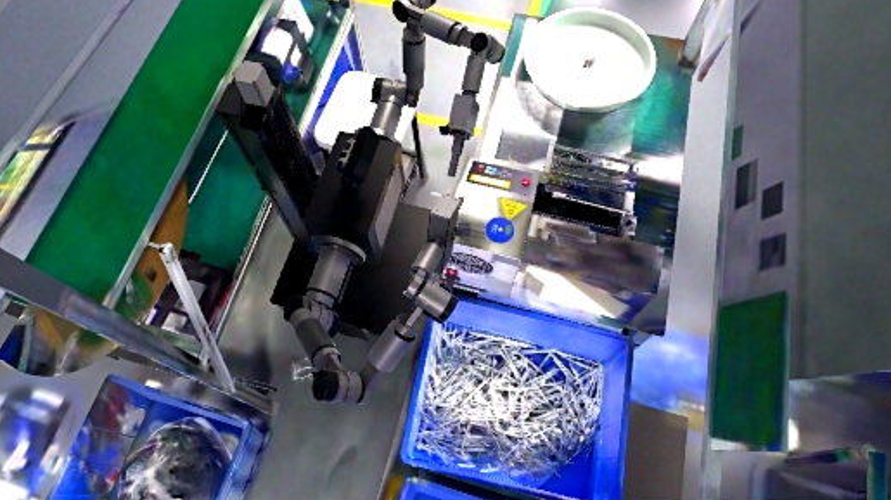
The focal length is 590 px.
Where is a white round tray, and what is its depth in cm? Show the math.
Pixel: (599, 38)
Endpoints: (524, 60), (655, 60)
Apparent size = 655 - 524 = 131 px
True size ≈ 40.0 cm
Depth = focal length * true size / apparent size = 590 * 40.0 / 131 = 180.2 cm
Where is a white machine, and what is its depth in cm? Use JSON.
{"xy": [532, 234], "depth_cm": 133.0}
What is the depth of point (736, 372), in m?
1.05
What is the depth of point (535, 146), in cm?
182.9
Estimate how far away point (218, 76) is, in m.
1.47
